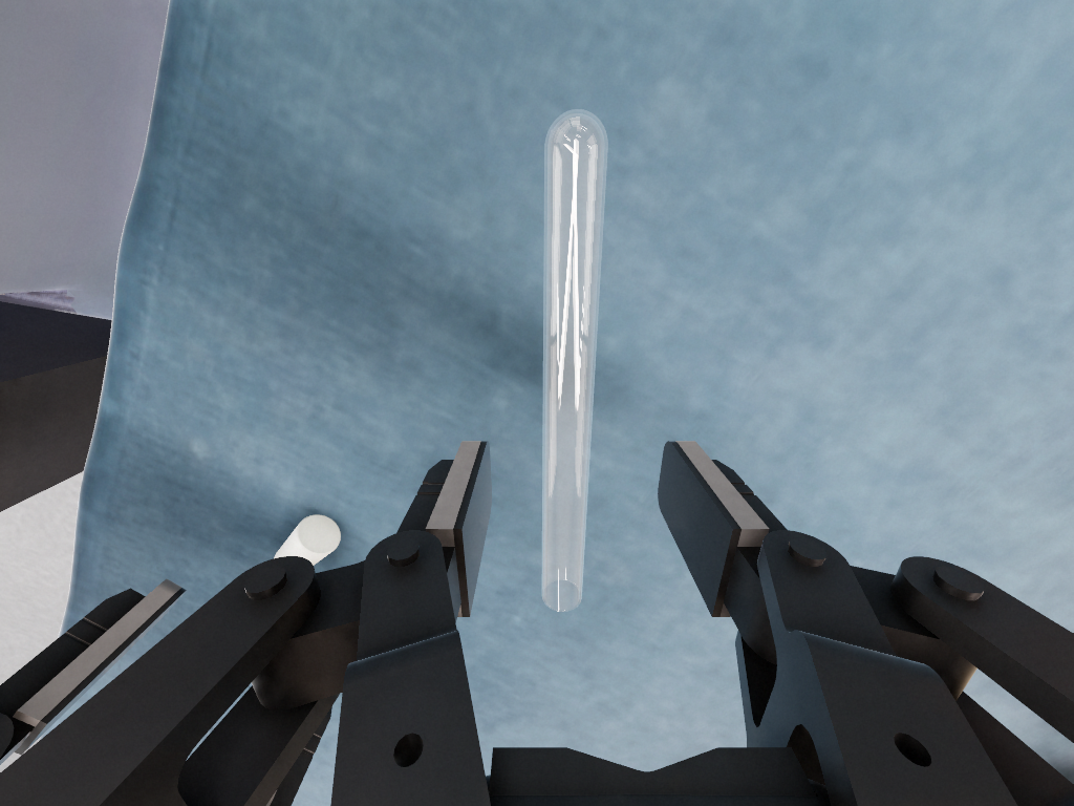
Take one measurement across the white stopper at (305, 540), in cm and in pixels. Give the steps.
Physical size: about 1.8 cm
Edges: (293, 531), (325, 556)
Apparent size = sqrt((325 - 293)^2 + (556 - 531)^2) = 41 px
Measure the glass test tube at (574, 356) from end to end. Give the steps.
Physical size: about 19.1 cm
Edges: (572, 609), (576, 109)
Apparent size = sqrt((576 - 572)^2 + (609 - 109)^2) = 500 px
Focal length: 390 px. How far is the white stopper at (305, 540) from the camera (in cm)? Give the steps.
Distance = focal length * physical size / apparent size = 390 * 1.8 / 41 = 17.1 cm
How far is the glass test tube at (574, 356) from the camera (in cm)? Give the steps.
Distance = focal length * physical size / apparent size = 390 * 19.1 / 500 = 14.9 cm
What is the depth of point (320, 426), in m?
0.17
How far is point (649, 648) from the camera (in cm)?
21.8
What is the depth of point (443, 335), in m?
0.15
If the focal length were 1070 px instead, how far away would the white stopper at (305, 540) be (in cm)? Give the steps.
Distance = focal length * physical size / apparent size = 1070 * 1.8 / 41 = 47.0 cm
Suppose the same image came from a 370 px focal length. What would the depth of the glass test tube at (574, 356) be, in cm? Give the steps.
Distance = focal length * physical size / apparent size = 370 * 19.1 / 500 = 14.1 cm
